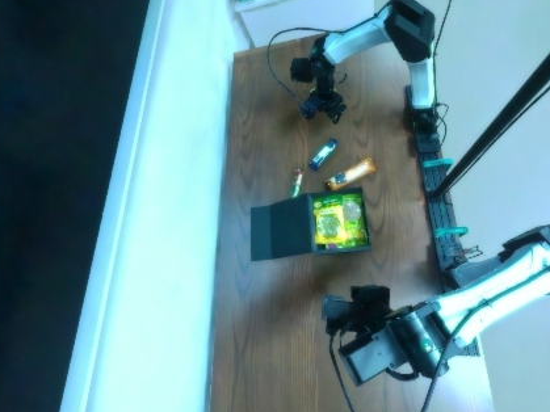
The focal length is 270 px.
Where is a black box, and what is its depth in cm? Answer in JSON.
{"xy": [293, 214], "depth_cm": 94.7}
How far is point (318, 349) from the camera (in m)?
0.847
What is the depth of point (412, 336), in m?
0.360
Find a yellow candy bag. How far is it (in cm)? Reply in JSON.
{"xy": [327, 228], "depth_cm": 91.5}
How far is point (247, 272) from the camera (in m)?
0.976
